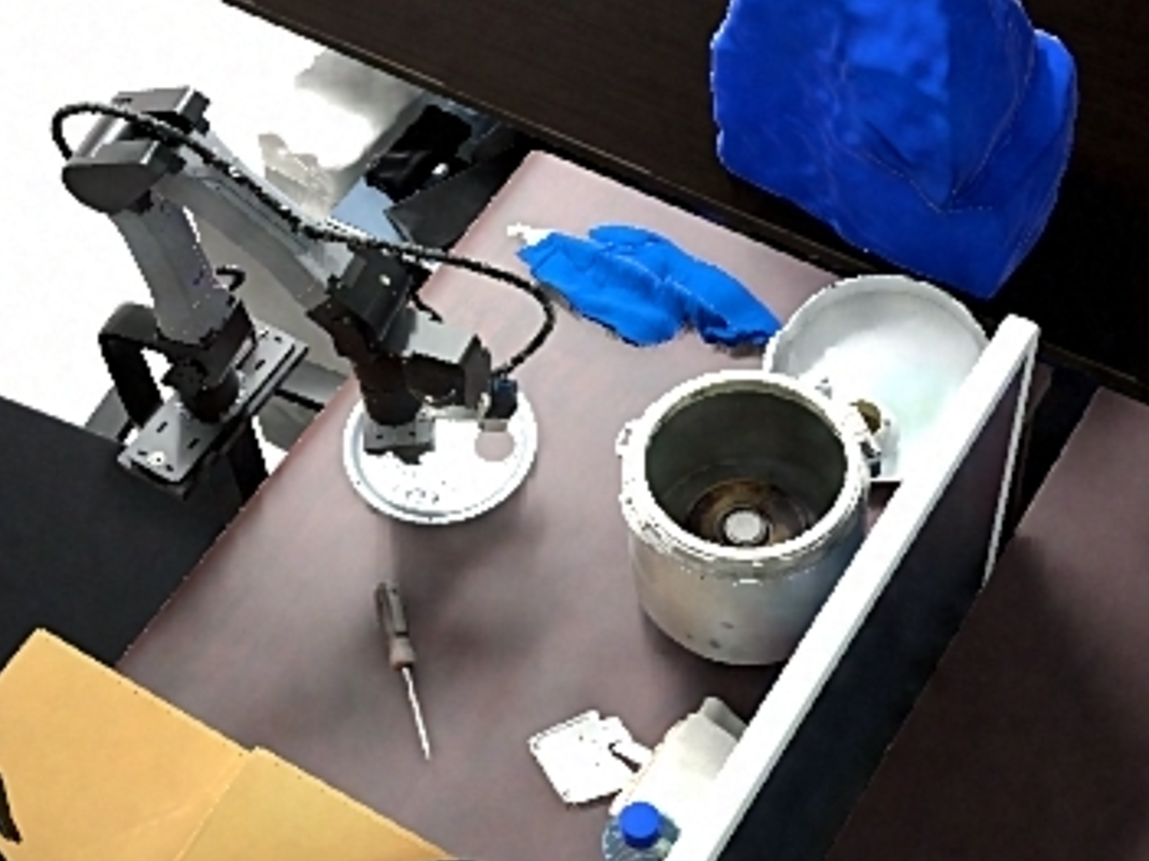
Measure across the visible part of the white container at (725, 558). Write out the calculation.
Physical span ≈ 25.4 cm
Opposite edges: (703, 654), (767, 373)
Apparent span = √((767 − 703)² + (654 − 373)²) = 288 px
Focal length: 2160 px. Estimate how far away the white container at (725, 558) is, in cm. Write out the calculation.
Distance from the camera = focal length × physical span ÷ apparent span = 2160 × 25.4 ÷ 288 = 190.5 cm
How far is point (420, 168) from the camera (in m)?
2.467
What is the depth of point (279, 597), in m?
2.040
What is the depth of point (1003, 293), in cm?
212.5
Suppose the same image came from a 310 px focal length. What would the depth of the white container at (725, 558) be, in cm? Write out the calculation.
Distance from the camera = focal length × physical span ÷ apparent span = 310 × 25.4 ÷ 288 = 27.3 cm
